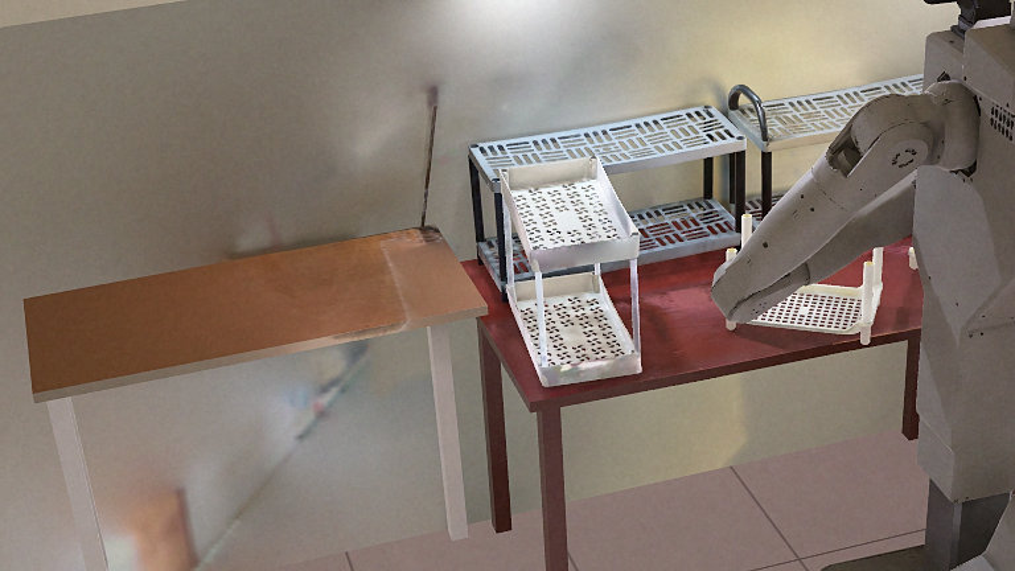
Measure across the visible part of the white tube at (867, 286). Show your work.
Real size ~ 12.7 cm
Edge pixels: (866, 322), (869, 261)
Size in pixels = sqrt((869 - 866)**2 + (322 - 261)**2) = 61 px
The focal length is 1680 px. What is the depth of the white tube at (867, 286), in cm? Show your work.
Depth = focal length * real size / size in pixels = 1680 * 12.7 / 61 = 349.8 cm
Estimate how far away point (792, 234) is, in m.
2.976
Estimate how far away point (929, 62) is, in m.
2.989
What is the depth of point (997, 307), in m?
2.963
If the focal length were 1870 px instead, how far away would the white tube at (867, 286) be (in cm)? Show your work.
Depth = focal length * real size / size in pixels = 1870 * 12.7 / 61 = 389.3 cm
